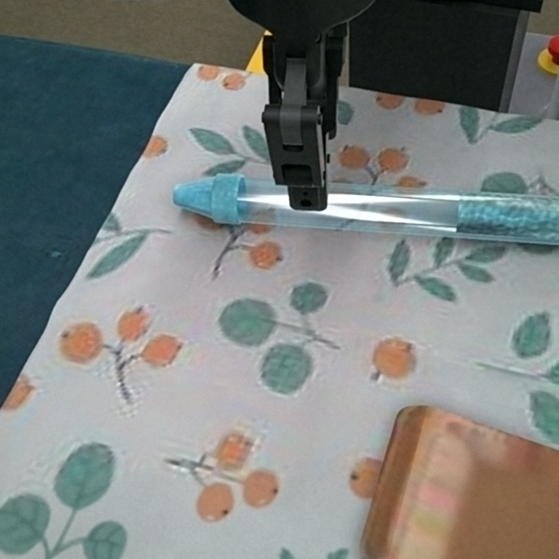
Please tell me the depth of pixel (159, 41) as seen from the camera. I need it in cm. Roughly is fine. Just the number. 177
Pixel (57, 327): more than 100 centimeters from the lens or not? No.
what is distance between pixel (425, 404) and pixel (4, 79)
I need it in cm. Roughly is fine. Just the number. 42
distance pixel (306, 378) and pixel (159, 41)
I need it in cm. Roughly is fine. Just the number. 149
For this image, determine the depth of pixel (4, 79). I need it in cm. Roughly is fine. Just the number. 61
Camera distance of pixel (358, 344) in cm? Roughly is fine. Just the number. 45
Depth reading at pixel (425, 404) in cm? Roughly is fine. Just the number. 42
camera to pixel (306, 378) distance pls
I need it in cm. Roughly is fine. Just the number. 44
